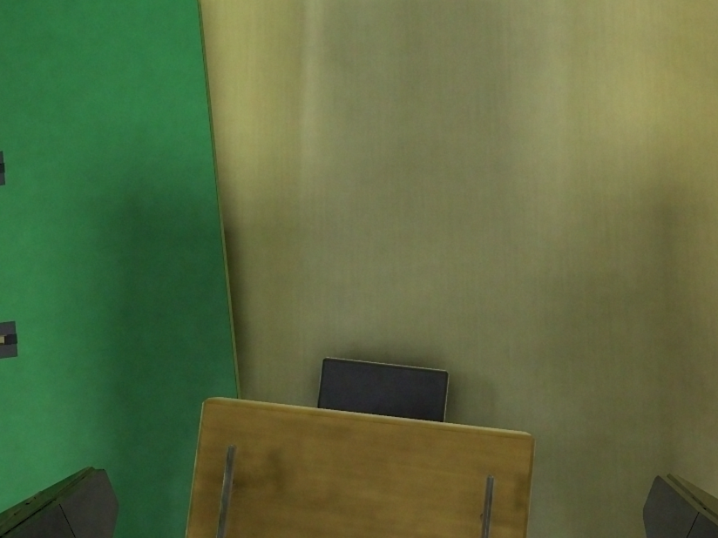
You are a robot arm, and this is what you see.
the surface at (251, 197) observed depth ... 232 mm
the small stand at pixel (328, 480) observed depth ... 160 mm
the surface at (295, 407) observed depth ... 163 mm
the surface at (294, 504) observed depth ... 160 mm
